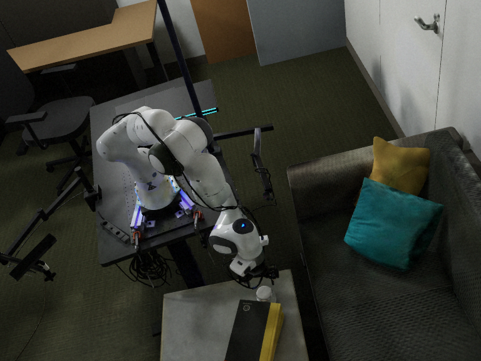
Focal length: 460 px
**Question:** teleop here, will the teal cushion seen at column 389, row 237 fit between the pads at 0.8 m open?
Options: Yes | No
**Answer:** Yes

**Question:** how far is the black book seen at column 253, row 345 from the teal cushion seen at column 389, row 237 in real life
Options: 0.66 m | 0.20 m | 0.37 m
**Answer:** 0.66 m

